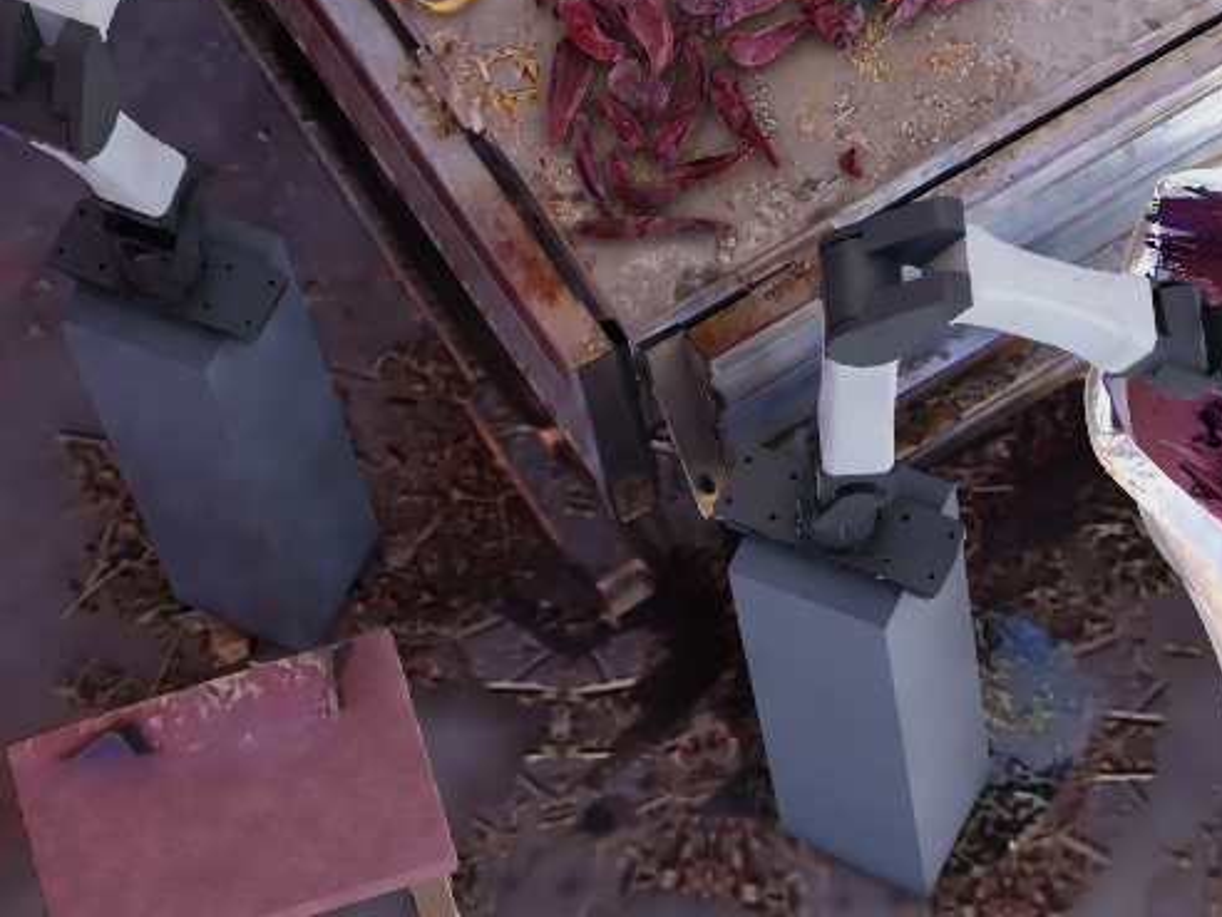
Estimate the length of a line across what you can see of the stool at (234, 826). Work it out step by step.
Real size ≈ 33.2 cm
Edges: (37, 884), (432, 768)
Size in the image = √((432 − 37)² + (884 − 768)²) = 412 px
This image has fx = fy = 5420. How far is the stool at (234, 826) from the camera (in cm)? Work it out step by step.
Depth = focal length × real size ÷ size in the image = 5420 × 33.2 ÷ 412 = 436.8 cm
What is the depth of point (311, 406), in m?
4.770
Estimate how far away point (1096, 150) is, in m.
4.595
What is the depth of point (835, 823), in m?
4.782
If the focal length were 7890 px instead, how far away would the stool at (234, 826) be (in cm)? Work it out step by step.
Depth = focal length × real size ÷ size in the image = 7890 × 33.2 ÷ 412 = 635.8 cm
